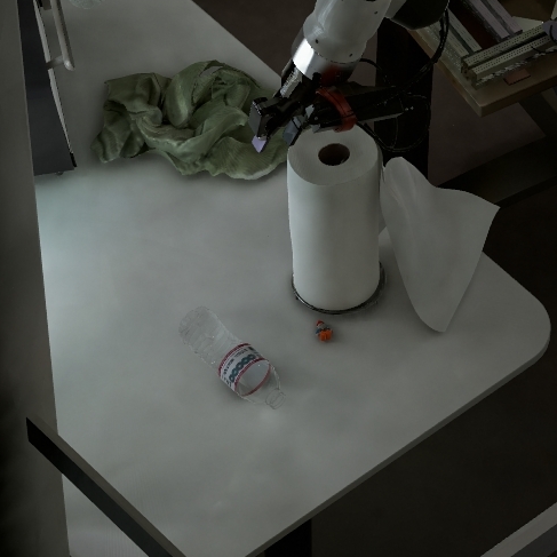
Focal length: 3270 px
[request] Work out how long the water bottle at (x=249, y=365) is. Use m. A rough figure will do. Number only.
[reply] 0.2
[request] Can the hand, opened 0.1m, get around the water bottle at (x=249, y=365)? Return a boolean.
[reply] true
